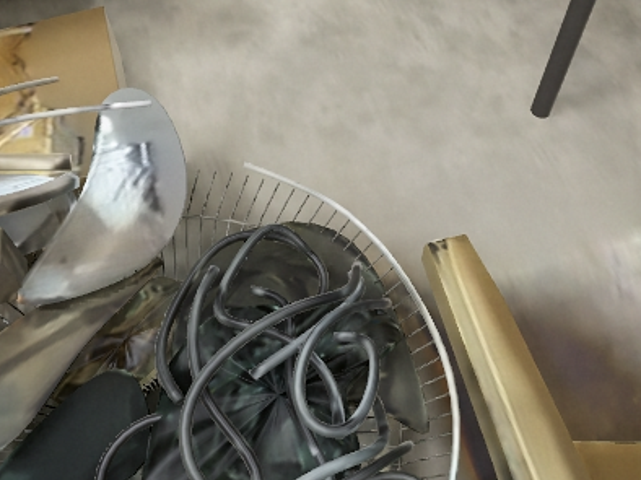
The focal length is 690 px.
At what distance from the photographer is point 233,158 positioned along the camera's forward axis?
0.60m

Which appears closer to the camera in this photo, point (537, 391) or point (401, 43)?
point (537, 391)

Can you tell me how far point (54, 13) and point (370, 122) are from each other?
0.30 meters

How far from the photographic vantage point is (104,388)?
1.424 ft

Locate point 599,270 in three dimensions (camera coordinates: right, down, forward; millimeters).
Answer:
(230, 25, 536)

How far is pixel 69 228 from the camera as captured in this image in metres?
0.46

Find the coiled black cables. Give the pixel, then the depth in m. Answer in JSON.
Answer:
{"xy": [261, 459], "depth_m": 0.374}

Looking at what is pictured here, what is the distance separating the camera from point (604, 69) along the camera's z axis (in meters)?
0.66

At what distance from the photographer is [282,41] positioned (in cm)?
67.3

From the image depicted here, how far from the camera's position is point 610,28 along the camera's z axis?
69.1 cm

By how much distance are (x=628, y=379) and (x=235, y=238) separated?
306 mm

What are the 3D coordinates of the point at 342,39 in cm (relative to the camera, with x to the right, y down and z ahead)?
(2.4, -18.9, 67.6)

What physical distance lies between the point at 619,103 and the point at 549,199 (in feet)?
0.47

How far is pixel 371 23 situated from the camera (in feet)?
2.26

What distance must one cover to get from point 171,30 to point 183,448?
0.45 metres

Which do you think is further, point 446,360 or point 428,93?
point 428,93

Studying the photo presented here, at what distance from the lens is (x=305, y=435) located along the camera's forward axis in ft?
1.22

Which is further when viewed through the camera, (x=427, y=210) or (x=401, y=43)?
(x=401, y=43)
